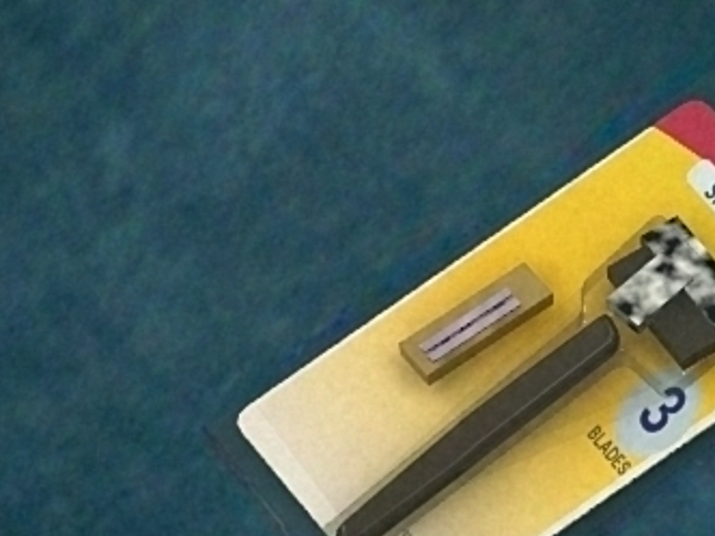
What's the spatial distance between the razor near (449, 416) and the spot at (332, 498)? Round it.
=> ~4 cm
distance from camera to the razor near (449, 416)? Round it.
=> I'd say 81 cm.
how far is the spot at (703, 377) from the spot at (414, 330) in real life
Round it.
=> About 9 cm, straight-line.
Report the point-to-point distance between the spot at (386, 403) and the spot at (470, 491). Round it.
=> 4 cm or so.
Can you measure the spot at (369, 403) to the spot at (694, 147)? Round it.
=> Looks like 13 cm.
